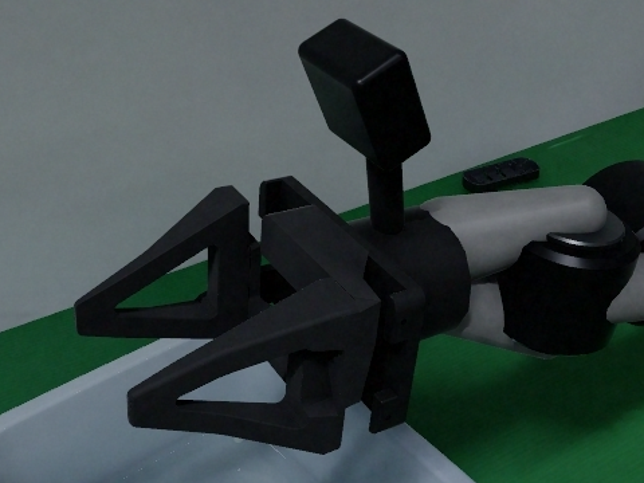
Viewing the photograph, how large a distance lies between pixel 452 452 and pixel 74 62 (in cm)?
38.1

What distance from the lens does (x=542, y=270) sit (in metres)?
0.354

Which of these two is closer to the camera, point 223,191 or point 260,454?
point 223,191

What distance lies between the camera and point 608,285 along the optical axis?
0.353 m

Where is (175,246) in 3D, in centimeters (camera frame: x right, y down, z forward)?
(-5.7, 0.2, 33.6)

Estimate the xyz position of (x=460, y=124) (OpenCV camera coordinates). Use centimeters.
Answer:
(14.1, -11.9, 88.1)

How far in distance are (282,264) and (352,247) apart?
0.029 meters

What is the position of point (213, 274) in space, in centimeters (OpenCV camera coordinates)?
(-4.5, 1.4, 36.0)

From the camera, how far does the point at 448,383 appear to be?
63.6 cm

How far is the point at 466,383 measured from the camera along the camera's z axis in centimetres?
63.6

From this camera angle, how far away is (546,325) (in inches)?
14.34

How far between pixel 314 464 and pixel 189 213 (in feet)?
0.817

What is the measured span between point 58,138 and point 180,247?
13.67 inches

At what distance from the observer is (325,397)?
31.6cm

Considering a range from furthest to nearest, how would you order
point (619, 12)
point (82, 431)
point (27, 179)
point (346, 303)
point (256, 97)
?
point (619, 12) > point (256, 97) > point (27, 179) > point (82, 431) > point (346, 303)

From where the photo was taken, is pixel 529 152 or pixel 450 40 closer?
pixel 450 40

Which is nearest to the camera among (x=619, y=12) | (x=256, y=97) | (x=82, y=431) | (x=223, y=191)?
(x=223, y=191)

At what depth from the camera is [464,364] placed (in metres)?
0.653

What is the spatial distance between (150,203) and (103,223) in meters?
0.041

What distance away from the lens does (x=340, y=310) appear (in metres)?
0.290

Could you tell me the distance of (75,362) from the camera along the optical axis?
2.165ft

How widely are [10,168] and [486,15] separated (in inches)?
18.15

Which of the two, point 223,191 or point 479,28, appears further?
point 479,28
